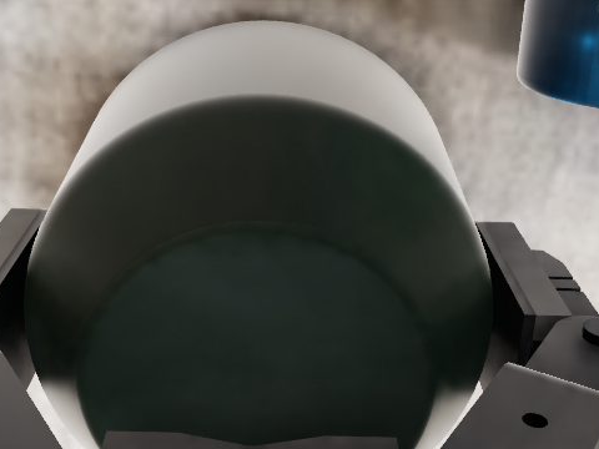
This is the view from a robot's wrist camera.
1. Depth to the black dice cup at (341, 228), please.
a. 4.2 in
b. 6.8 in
a. 4.2 in
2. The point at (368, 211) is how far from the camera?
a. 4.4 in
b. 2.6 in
a. 4.4 in
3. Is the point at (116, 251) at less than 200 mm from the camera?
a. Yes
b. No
a. Yes
